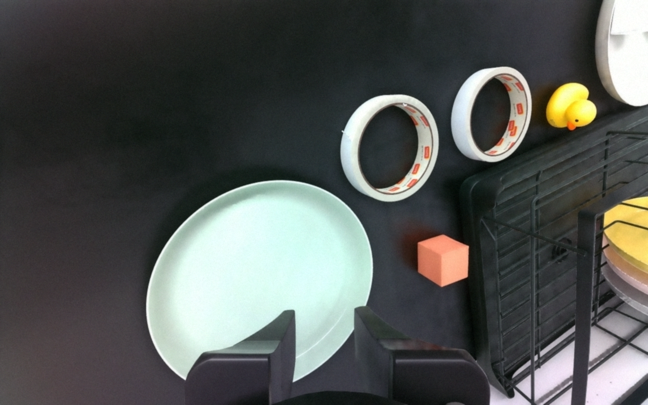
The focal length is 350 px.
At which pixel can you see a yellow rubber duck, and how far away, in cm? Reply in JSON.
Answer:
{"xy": [575, 107], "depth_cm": 36.9}

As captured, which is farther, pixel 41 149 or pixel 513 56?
pixel 513 56

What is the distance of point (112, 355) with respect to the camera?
0.260m

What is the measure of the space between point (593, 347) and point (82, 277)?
0.612 meters

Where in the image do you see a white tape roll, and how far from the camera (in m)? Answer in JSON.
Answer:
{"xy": [352, 140], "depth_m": 0.280}

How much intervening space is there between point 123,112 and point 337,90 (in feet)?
0.513

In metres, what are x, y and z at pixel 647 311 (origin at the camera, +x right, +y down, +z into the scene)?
(0.376, 0.126, 0.406)

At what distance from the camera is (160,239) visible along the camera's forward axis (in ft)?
0.836

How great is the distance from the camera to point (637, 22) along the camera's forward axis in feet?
1.244

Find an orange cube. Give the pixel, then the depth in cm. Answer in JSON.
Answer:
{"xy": [439, 262], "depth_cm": 33.6}

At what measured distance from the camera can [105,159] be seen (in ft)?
0.749

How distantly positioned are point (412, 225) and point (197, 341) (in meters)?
0.224

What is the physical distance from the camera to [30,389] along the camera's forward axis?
242 mm

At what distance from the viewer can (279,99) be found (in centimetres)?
26.7

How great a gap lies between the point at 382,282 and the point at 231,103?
22.4cm

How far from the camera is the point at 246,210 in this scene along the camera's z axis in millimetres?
273

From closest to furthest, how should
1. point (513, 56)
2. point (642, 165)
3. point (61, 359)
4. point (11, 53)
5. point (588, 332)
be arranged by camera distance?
point (11, 53), point (61, 359), point (588, 332), point (513, 56), point (642, 165)

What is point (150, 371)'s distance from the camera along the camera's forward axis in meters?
0.275

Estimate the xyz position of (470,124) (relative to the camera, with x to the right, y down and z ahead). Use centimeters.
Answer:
(13.7, -7.4, 32.8)

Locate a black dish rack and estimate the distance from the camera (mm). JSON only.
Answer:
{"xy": [582, 269], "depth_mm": 281}

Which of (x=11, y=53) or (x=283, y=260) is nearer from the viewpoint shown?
(x=11, y=53)
